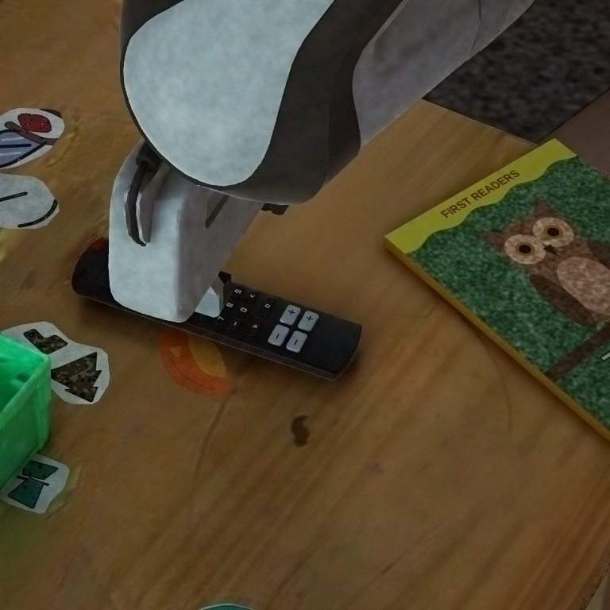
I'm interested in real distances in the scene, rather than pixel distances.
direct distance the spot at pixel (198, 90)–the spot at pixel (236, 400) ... 319 millimetres
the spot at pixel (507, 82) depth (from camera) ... 2507 millimetres
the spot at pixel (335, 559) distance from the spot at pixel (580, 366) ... 169 millimetres
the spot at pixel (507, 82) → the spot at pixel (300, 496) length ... 1725 millimetres
